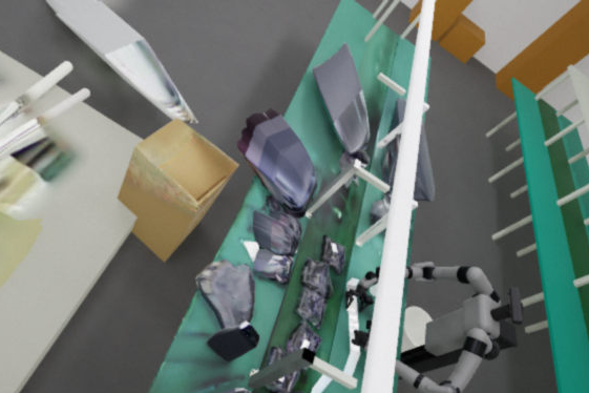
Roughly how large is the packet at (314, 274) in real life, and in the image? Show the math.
Real span: about 18.6 cm
Endpoints: (302, 267), (331, 284)
Apparent span = sqrt((331 - 302)^2 + (284 - 267)^2) = 34 px
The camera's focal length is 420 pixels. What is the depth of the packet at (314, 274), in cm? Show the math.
Depth = focal length * real span / apparent span = 420 * 18.6 / 34 = 229.8 cm
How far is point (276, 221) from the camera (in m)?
2.236
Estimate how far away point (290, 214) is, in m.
2.337
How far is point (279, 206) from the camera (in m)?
2.367
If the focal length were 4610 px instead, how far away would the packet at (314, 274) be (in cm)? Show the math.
Depth = focal length * real span / apparent span = 4610 * 18.6 / 34 = 2521.9 cm
